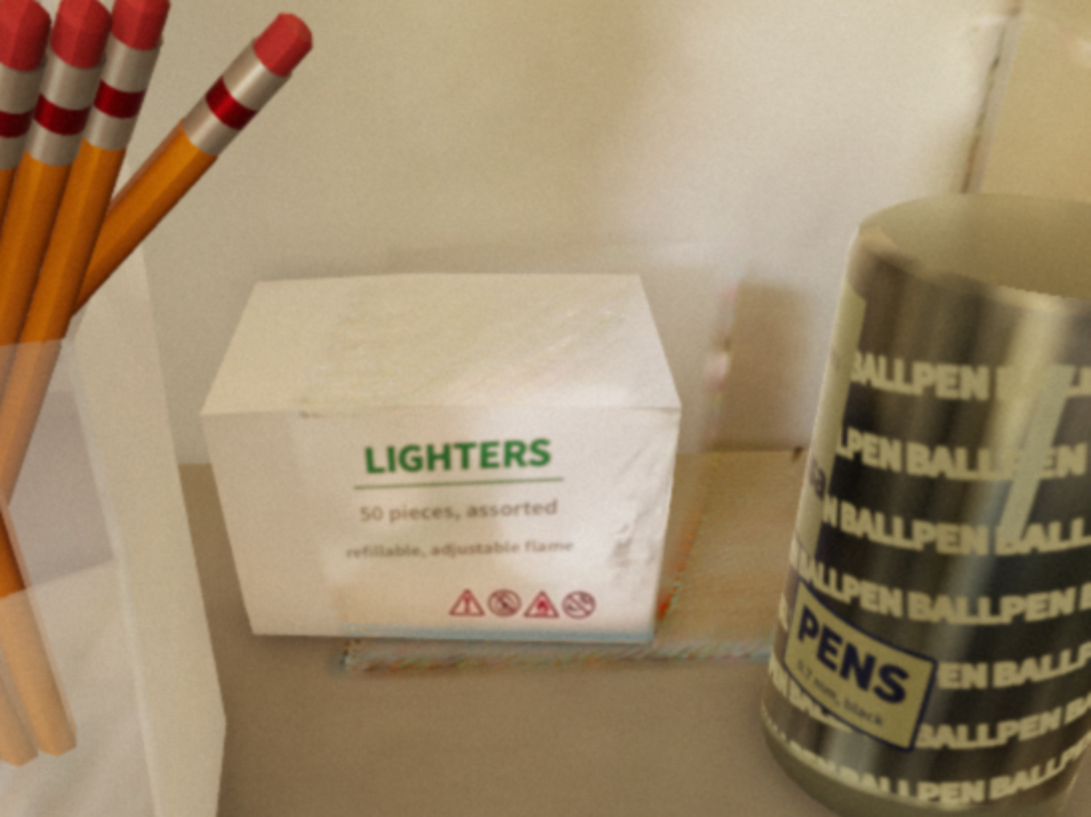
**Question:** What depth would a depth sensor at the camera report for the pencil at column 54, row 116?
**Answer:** 155 millimeters.

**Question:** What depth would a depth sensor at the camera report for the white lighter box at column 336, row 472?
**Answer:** 351 millimeters.

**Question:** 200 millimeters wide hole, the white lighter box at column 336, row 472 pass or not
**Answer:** Yes.

